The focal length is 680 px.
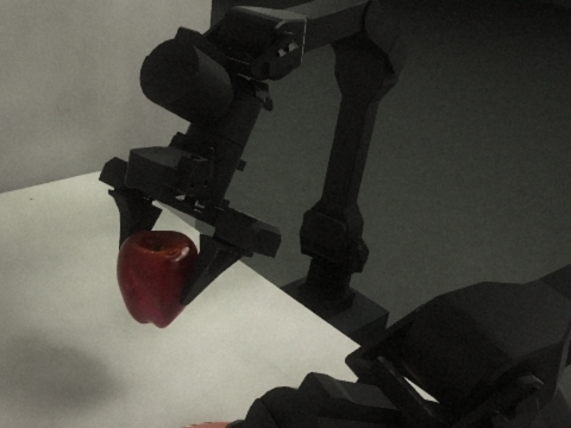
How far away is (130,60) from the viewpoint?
1056 mm

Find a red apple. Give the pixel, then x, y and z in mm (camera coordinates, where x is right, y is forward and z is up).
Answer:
[161, 255], at (-112, 606, -37)

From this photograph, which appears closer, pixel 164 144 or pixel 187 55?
pixel 187 55

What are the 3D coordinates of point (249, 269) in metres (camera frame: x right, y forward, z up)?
(-0.048, 0.885, -0.072)

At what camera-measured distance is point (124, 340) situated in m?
0.73

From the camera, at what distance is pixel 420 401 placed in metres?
0.35

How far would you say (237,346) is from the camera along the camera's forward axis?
29.28 inches

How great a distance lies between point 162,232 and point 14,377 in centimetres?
20.7

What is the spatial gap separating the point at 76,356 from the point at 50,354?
0.03 m

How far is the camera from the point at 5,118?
936mm

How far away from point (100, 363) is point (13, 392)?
89 mm

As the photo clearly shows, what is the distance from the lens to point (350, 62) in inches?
33.04

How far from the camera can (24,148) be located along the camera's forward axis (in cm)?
97.8

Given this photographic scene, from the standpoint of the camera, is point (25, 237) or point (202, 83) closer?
point (202, 83)

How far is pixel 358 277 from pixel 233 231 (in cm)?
177.4

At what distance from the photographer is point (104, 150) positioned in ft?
3.58

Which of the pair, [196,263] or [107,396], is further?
[107,396]

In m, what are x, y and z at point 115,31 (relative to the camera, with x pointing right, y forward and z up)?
(-0.257, 1.015, 0.277)
